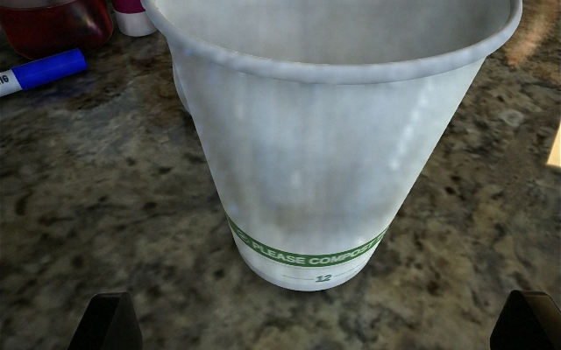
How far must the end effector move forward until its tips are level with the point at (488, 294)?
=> 3.1 centimeters
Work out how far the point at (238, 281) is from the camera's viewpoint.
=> 16.2 centimeters
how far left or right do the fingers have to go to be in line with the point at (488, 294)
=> Right by 7.3 centimeters
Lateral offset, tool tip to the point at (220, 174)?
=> Left by 2.6 centimeters
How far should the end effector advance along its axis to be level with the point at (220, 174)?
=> 2.4 centimeters
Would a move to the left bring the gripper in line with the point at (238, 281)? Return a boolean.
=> True
